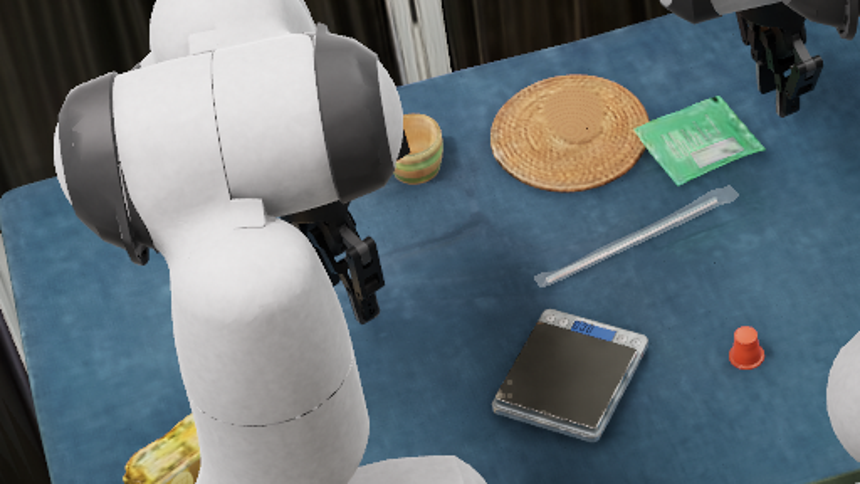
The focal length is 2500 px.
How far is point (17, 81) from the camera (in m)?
2.477
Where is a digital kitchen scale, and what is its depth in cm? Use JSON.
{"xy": [580, 389], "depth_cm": 221.6}
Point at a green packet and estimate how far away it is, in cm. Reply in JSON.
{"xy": [706, 121], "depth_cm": 243.5}
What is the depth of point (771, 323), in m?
2.264
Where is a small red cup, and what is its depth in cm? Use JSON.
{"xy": [743, 353], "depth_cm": 222.2}
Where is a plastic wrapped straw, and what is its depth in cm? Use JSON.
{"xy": [697, 209], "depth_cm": 236.0}
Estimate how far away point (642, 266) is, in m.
2.328
